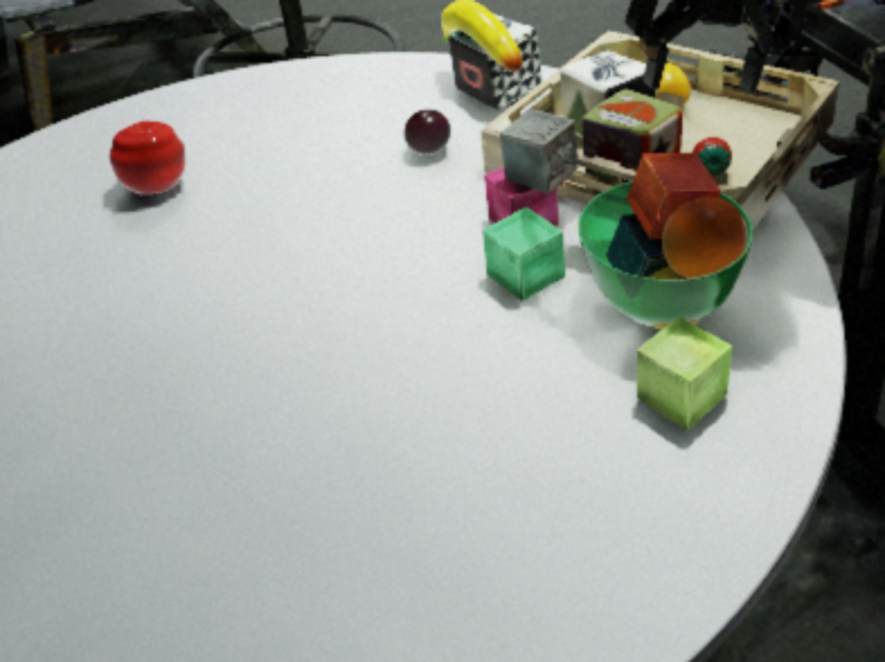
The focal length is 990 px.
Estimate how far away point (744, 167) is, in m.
1.08
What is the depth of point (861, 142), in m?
1.12
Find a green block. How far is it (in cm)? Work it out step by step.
Location: (521, 260)
Edges: (506, 217), (542, 289)
Apparent size = √((542 − 506)² + (289 − 217)²) = 80 px
Physical size ≈ 7.5 cm
Distance from the camera = focal length × physical size / apparent size = 990 × 7.5 / 80 = 92.8 cm
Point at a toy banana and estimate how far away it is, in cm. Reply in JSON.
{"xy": [480, 32], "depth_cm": 115.3}
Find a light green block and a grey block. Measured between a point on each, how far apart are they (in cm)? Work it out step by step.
Light green block: at (681, 361), depth ≈ 77.1 cm
Grey block: at (543, 136), depth ≈ 95.0 cm
Offset in the image plane ≈ 21.6 cm
Depth offset = 95.0 − 77.1 = 17.9 cm
Distance = √(offset in the image plane² + depth offset²) = √(21.6² + 17.9²) = 28.1 cm
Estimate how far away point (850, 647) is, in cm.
140.3
